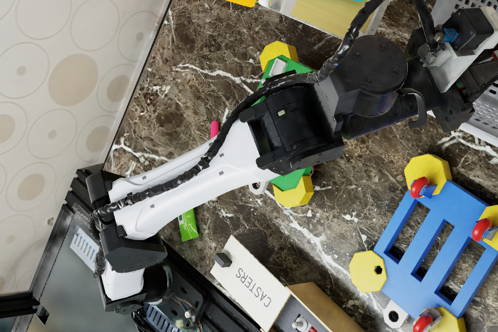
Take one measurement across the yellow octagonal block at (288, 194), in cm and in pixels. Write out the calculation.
Physical size ≈ 5.6 cm
Edges: (275, 198), (313, 187)
Apparent size = √((313 − 275)² + (198 − 187)²) = 40 px
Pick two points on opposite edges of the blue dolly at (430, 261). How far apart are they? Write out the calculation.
Physical size ≈ 20.5 cm
Edges: (389, 326), (473, 194)
Apparent size = √((473 − 389)² + (326 − 194)²) = 156 px
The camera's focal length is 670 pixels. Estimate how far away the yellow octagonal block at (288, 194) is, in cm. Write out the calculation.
Depth = focal length × physical size ÷ apparent size = 670 × 5.6 ÷ 40 = 93.8 cm
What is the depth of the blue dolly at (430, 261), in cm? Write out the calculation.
Depth = focal length × physical size ÷ apparent size = 670 × 20.5 ÷ 156 = 88.0 cm
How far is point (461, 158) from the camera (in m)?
0.85
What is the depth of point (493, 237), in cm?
79.0
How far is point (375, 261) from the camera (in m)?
0.88
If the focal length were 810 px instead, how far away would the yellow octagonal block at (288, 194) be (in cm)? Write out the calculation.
Depth = focal length × physical size ÷ apparent size = 810 × 5.6 ÷ 40 = 113.4 cm
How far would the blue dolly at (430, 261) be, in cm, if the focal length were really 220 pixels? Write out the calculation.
Depth = focal length × physical size ÷ apparent size = 220 × 20.5 ÷ 156 = 28.9 cm
